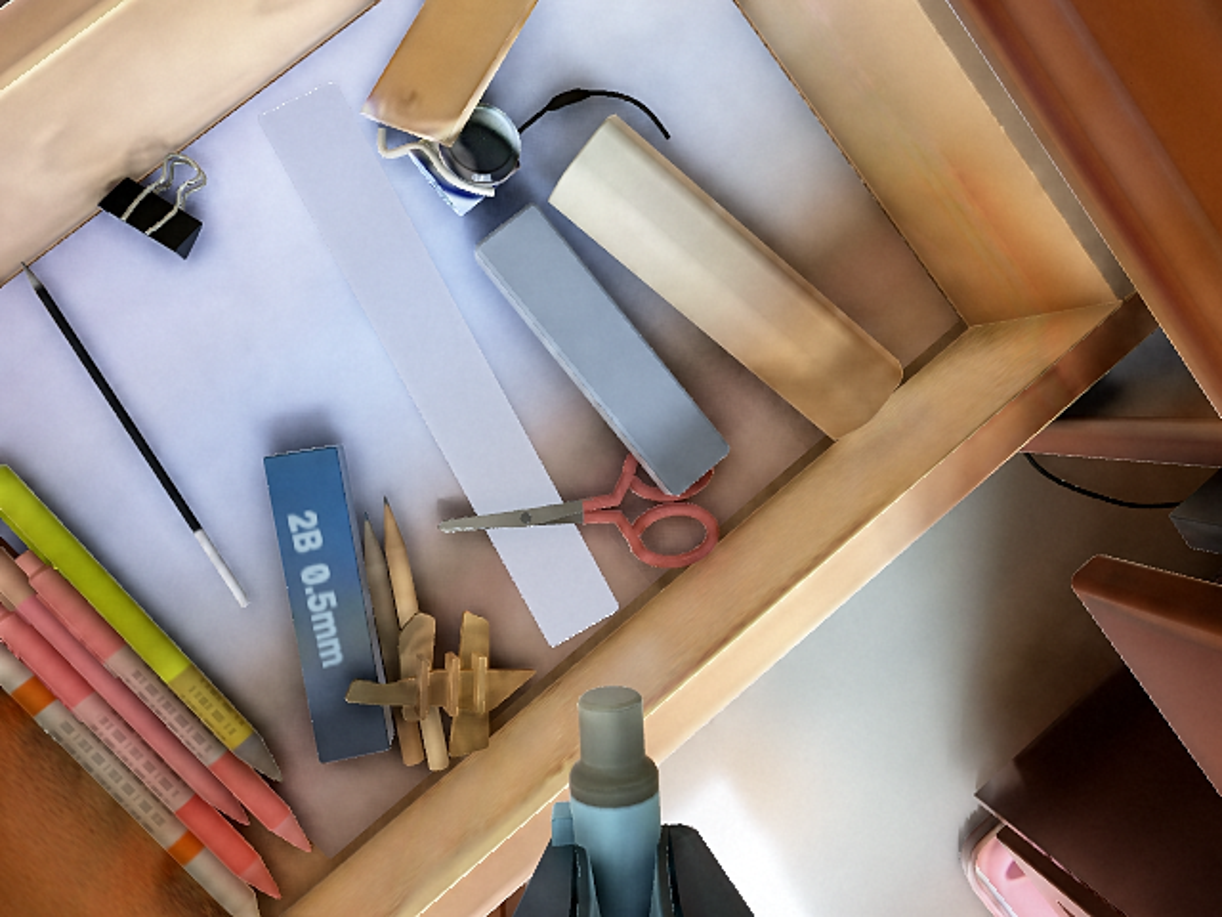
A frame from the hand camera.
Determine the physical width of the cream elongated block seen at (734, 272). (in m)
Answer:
0.033
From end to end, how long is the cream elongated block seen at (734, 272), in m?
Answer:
0.125
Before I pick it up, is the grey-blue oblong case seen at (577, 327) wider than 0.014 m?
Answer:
Yes
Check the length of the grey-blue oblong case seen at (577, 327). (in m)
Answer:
0.105
